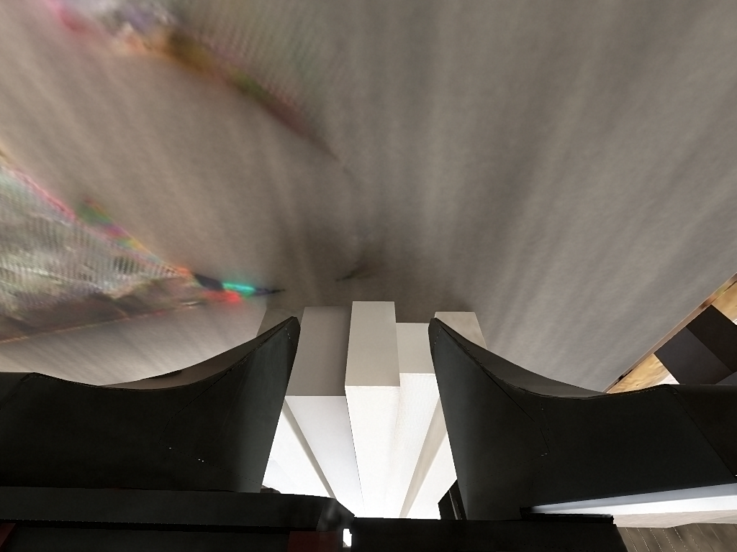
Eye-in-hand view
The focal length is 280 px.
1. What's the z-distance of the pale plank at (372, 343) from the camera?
141 millimeters
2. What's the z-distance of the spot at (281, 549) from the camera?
25 millimeters
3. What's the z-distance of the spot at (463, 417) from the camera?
98 millimeters
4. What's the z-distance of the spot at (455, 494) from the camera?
305 millimeters
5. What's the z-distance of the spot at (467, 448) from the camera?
96 millimeters
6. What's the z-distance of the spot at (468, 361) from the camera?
93 millimeters
